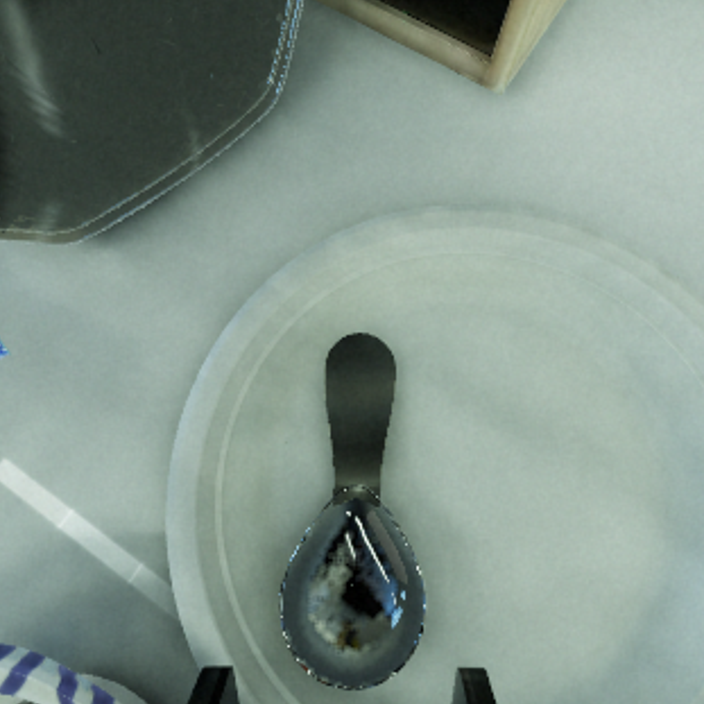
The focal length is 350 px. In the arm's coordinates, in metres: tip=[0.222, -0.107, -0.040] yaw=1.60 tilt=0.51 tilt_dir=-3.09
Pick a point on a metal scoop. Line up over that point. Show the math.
Metal scoop: at (327, 562)
Going straight down, the gripper lands at: (349, 615)
Gap right in the picture ≈ -0.008 m
Gap up in the picture ≈ 0.017 m
Picture right, in the arm's axes = (cos(yaw), sin(yaw)) = (cos(1.60), sin(1.60)) = (-0.029, 1.000)
Picture up, in the arm's axes = (-sin(yaw), cos(yaw)) = (-1.000, -0.029)
Move = gap right × picture right + gap up × picture up = -0.008 × (-0.029, 1.000) + 0.017 × (-1.000, -0.029) = (-0.017, -0.008) m
Goal = tip + move = (0.222, -0.107) + (-0.017, -0.008) = (0.205, -0.115) m
Distance to move = √((-0.017)² + (-0.008)²) = 0.019 m
Lined up before the move (within 0.02 m)? 0.019 < 0.02, so yes
